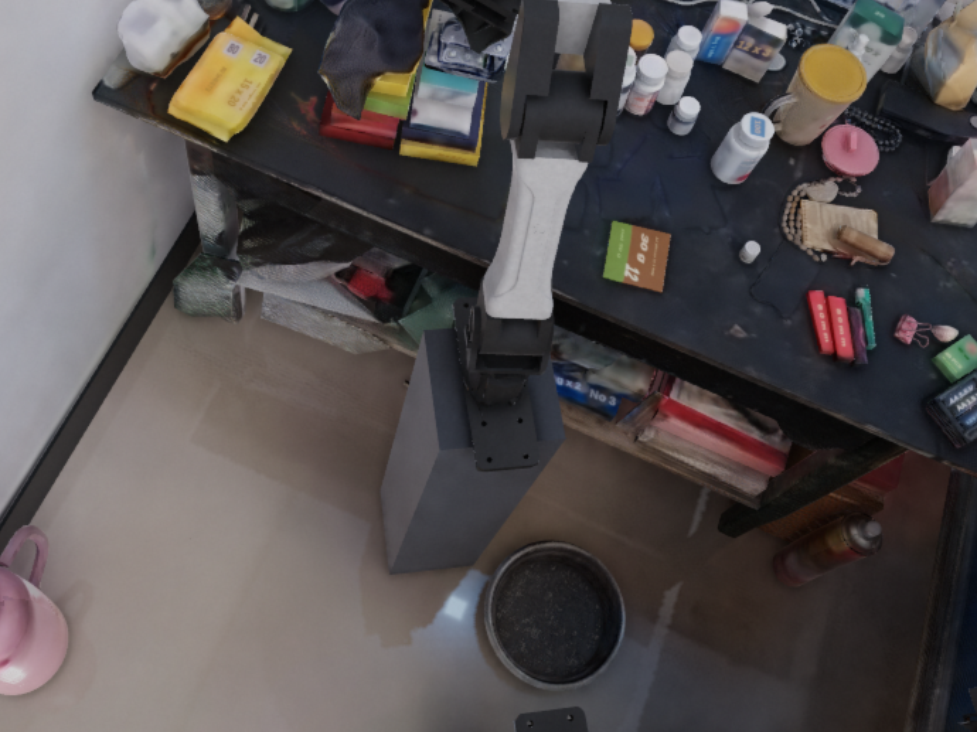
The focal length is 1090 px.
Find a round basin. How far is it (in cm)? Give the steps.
Location: (571, 603)
Opposite edges: (555, 540), (555, 690)
Size in pixels = 690 - 540 = 150 px
True size ≈ 23.0 cm
Depth = focal length × true size / size in pixels = 1090 × 23.0 / 150 = 167.1 cm
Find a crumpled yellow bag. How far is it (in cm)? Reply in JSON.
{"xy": [973, 31], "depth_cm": 138.5}
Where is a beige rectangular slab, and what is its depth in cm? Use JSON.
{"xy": [814, 234], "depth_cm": 133.9}
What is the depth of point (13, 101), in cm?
116.6
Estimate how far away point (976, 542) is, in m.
1.374
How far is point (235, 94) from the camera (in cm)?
128.7
